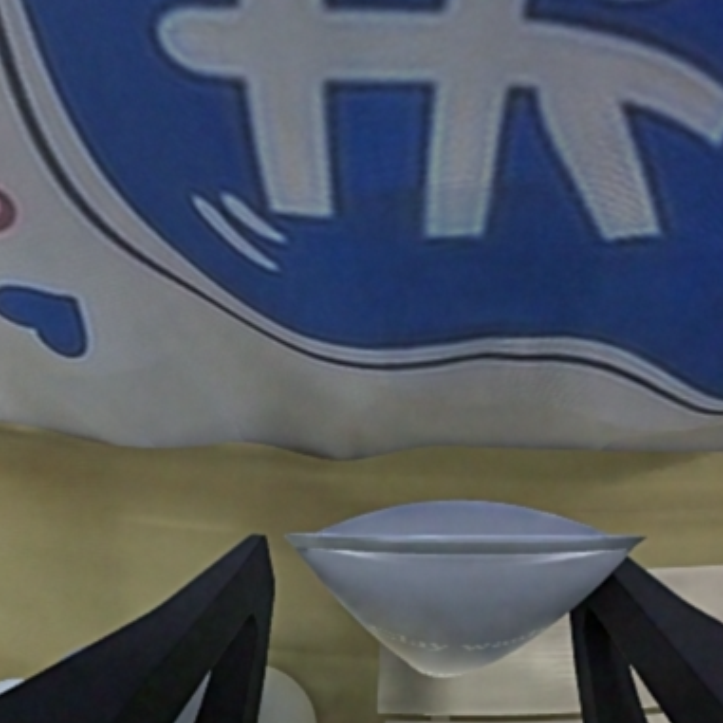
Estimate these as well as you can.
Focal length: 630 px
The grey-blue cleanser tube at (450, 610) — depth, in cm?
=> 7.9
The point at (312, 665) — depth, in cm?
=> 29.8
The point at (333, 164) — depth, in cm?
=> 14.5
